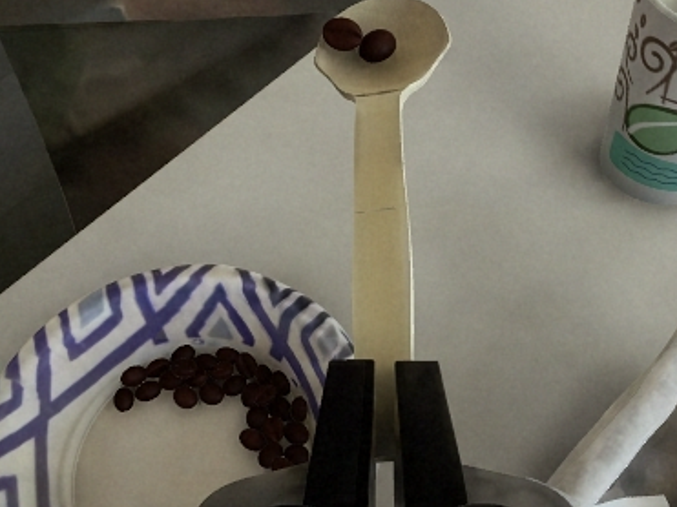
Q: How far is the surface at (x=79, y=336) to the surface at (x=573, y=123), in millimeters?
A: ~292 mm
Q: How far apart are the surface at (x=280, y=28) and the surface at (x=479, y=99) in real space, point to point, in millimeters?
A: ~205 mm
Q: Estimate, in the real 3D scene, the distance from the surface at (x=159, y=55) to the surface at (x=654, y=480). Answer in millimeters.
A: ~463 mm
